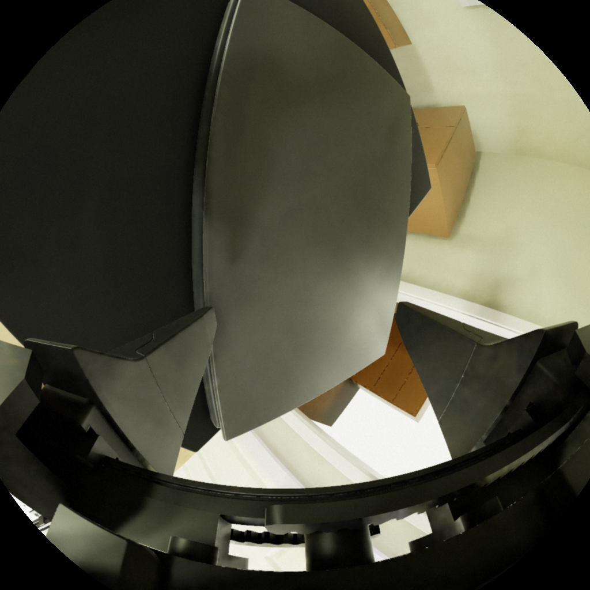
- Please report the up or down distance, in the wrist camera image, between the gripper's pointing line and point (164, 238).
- 33 mm up
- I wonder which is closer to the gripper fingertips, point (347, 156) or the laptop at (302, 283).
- The laptop at (302, 283)
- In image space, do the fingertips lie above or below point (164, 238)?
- Below
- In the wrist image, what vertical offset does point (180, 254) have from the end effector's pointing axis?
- 22 mm up
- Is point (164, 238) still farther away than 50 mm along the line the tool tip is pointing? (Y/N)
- N
